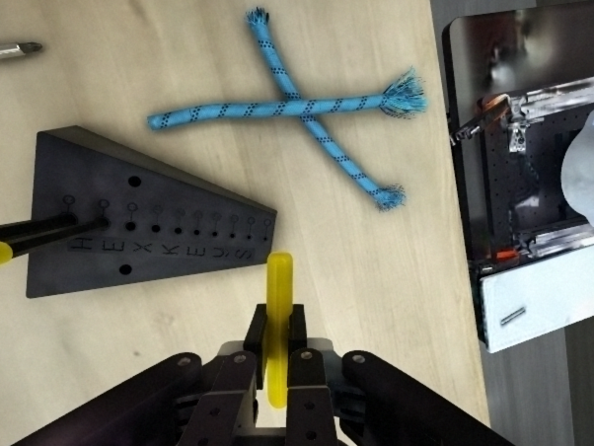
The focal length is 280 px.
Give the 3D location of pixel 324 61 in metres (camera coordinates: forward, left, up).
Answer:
(0.289, -0.028, 0.164)

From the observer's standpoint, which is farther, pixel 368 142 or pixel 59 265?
pixel 368 142

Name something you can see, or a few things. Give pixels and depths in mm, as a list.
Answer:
- blue rope (357, 176): 298 mm
- medium yellow hex key (42, 241): 161 mm
- black stand (111, 184): 233 mm

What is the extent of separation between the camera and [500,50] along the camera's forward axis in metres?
0.468

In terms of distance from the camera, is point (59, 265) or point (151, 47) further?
point (151, 47)

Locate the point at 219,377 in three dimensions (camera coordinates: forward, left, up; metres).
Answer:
(0.094, 0.025, -0.050)

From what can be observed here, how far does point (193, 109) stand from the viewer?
0.262m

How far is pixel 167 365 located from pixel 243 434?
3.9cm

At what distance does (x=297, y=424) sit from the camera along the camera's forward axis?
0.069 metres

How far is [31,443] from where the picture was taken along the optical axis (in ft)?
0.227

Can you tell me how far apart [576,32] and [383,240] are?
55.0 centimetres

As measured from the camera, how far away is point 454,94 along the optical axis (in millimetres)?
466

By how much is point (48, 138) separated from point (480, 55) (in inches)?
23.00

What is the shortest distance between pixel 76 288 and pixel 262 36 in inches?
10.76

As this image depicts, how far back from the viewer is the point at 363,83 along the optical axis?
0.982 ft

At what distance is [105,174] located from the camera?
230mm

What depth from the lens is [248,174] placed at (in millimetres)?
290

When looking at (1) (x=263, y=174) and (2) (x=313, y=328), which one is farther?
(2) (x=313, y=328)
